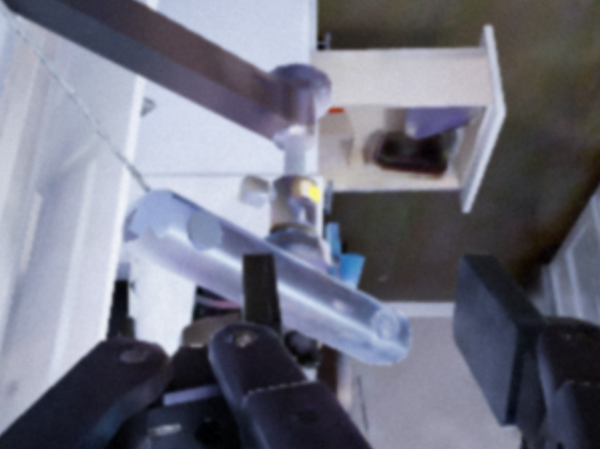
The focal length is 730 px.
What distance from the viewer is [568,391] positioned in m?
0.10

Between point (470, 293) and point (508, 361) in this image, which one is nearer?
point (508, 361)

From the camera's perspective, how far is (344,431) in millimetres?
90

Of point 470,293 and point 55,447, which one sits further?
point 470,293

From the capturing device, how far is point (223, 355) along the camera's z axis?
4.49 inches

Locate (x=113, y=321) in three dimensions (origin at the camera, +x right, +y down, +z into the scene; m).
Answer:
(-0.523, 0.273, 2.013)

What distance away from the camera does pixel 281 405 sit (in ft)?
0.31

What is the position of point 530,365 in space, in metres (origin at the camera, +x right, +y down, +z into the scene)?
(0.039, 0.024, 0.130)

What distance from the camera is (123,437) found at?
0.369 ft

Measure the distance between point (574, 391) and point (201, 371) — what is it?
0.183 feet

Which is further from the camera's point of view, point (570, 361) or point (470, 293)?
point (470, 293)

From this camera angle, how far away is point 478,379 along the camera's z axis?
154 mm

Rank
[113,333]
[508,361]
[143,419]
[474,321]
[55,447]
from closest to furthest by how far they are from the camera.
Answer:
[55,447] < [143,419] < [508,361] < [474,321] < [113,333]

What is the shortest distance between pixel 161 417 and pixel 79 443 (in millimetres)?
21

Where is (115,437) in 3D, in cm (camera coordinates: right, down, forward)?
(-2.9, 3.4, 11.3)

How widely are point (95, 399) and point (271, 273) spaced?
56mm

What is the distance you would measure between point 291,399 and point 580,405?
0.04 metres

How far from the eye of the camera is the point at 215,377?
11.8 centimetres

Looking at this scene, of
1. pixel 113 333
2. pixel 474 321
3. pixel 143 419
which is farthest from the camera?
pixel 113 333

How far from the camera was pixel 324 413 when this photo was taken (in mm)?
93

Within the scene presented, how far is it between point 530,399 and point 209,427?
56 millimetres

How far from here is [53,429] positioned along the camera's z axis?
0.09m

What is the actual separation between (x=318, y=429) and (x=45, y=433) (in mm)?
36
